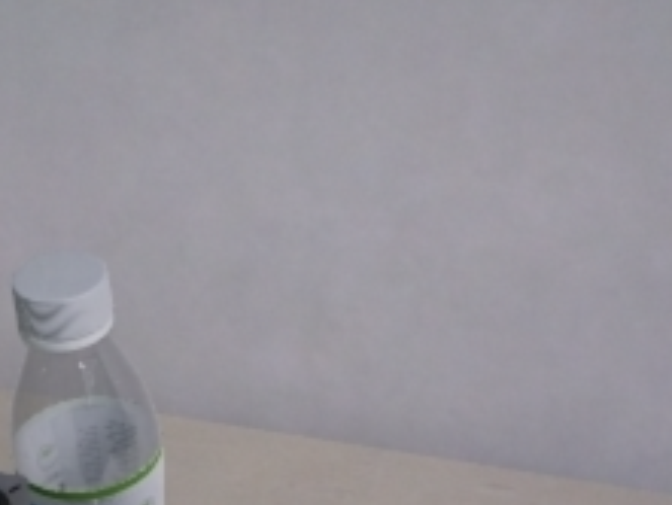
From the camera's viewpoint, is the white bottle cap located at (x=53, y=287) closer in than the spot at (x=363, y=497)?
Yes
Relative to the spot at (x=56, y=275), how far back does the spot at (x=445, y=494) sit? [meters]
Roughly 0.217 m
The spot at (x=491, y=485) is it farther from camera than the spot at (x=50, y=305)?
Yes
